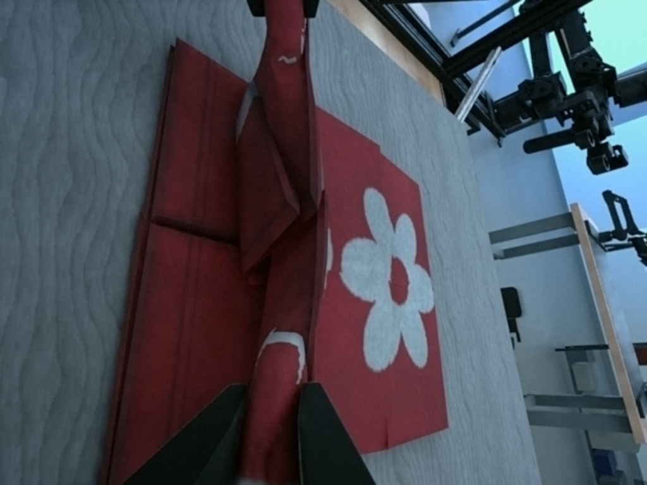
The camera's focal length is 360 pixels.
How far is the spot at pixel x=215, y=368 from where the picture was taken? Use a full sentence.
The distance between the lens and the spot at pixel x=215, y=368 is 134 mm.
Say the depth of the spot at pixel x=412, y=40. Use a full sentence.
By my estimate, the spot at pixel x=412, y=40 is 582 mm from the camera.
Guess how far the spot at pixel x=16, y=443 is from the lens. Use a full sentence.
The z-distance from the camera to the spot at pixel x=16, y=443 is 97 mm.
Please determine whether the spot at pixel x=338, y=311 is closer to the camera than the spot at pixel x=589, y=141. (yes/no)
Yes.
